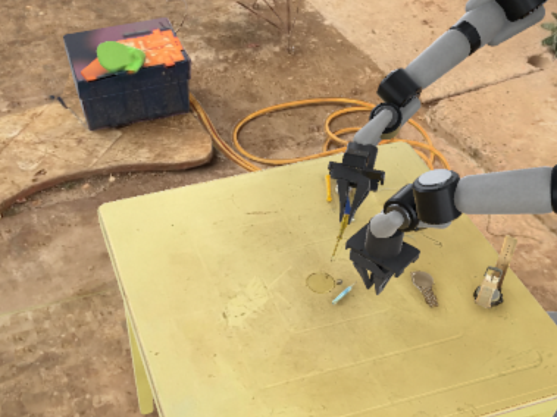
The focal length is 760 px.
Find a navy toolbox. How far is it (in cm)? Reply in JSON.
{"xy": [131, 91], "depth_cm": 274.1}
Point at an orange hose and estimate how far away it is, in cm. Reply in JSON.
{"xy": [269, 160], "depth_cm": 267.2}
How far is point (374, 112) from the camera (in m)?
1.374
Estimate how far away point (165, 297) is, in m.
1.337
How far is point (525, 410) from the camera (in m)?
1.178
